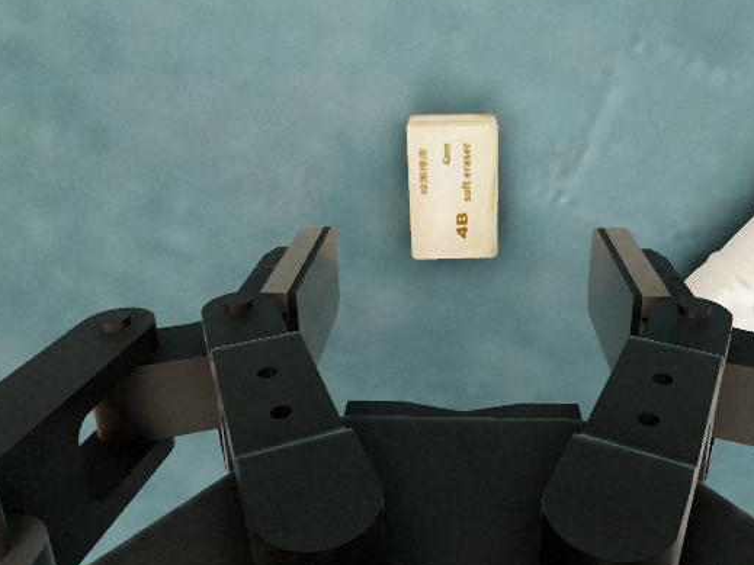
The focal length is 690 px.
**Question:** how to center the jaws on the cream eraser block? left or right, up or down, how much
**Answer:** left 0.001 metres, up 0.006 metres

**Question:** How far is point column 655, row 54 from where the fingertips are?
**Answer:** roughly 0.098 metres

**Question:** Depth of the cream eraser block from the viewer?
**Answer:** roughly 0.207 metres

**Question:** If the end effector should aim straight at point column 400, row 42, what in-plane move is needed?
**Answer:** left 0.019 metres, up 0.043 metres

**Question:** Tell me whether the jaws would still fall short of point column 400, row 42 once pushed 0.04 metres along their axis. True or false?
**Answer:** true

